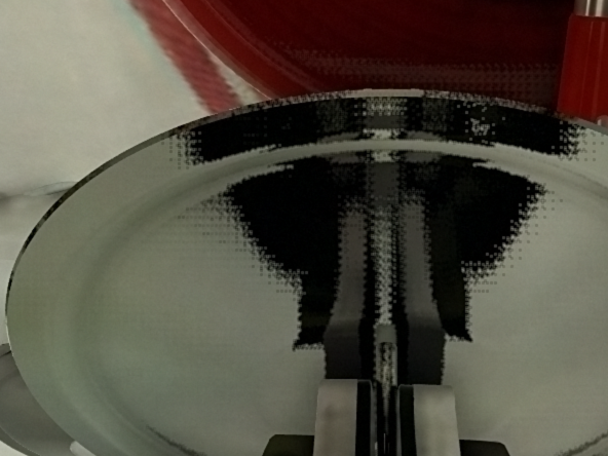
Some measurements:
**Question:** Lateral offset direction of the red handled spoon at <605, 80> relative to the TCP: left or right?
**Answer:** Right

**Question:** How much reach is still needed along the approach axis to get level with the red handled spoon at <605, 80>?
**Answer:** 0.077 meters

